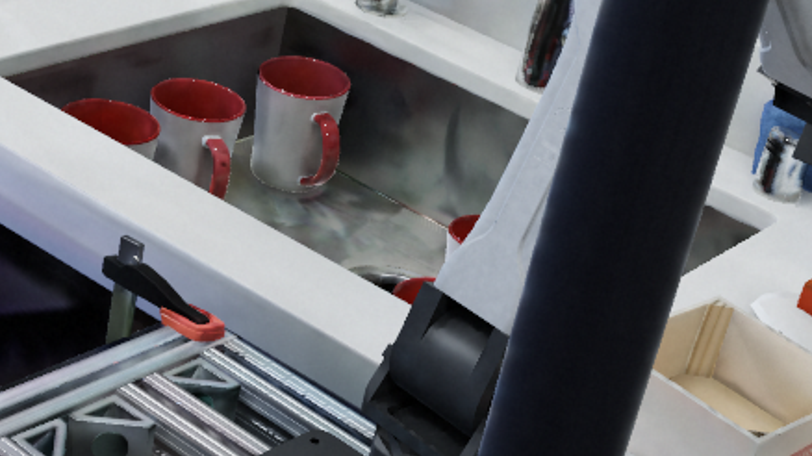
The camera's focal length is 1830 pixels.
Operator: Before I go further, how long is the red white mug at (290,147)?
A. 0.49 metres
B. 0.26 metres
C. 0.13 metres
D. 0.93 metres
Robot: C
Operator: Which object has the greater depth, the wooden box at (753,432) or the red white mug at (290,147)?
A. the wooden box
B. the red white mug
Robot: B
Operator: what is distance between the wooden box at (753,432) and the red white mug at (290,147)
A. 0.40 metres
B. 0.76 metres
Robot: B
